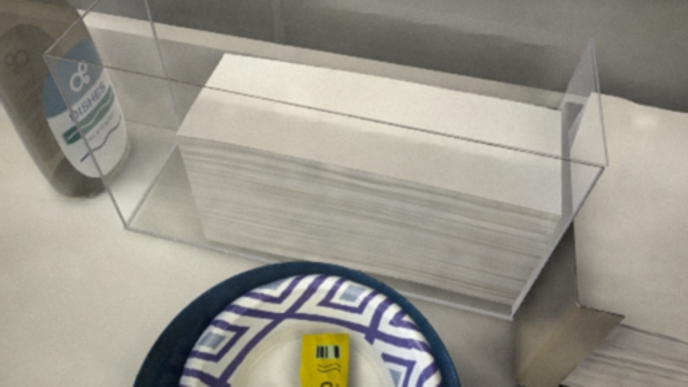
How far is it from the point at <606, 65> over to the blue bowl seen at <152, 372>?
About 348 mm.
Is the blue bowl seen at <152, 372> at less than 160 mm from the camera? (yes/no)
No.
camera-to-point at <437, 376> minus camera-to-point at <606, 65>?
About -69 mm.
